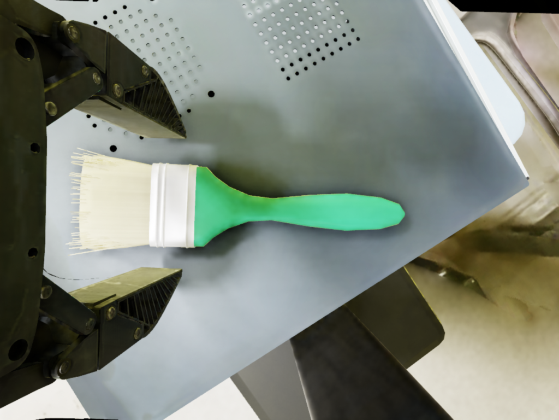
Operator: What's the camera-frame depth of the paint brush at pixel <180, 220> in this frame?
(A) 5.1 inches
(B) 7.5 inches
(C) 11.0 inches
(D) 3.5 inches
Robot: B
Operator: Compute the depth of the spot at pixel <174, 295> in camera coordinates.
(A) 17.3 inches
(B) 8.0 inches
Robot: B
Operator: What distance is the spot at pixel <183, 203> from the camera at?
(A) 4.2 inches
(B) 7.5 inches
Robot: B
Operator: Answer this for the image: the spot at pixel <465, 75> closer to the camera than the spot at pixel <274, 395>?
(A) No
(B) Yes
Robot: B
